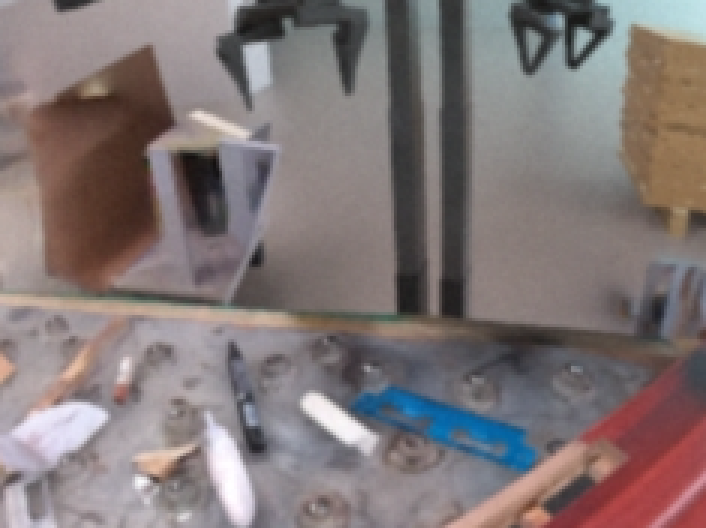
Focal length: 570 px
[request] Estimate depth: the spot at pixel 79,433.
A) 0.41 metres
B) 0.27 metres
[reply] A)
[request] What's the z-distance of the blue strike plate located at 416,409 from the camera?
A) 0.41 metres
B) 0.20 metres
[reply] A)
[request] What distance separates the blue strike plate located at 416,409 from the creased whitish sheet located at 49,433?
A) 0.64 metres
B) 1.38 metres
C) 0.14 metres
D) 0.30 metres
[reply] D)
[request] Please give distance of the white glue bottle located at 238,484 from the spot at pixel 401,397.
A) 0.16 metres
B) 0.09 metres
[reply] A)
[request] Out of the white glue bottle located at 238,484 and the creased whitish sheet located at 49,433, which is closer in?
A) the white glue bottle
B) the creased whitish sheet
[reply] A)
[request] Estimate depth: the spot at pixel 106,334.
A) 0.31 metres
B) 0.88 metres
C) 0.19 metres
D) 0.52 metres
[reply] D)
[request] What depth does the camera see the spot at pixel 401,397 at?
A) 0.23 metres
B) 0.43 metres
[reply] B)
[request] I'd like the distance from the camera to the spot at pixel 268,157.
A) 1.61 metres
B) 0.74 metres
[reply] A)
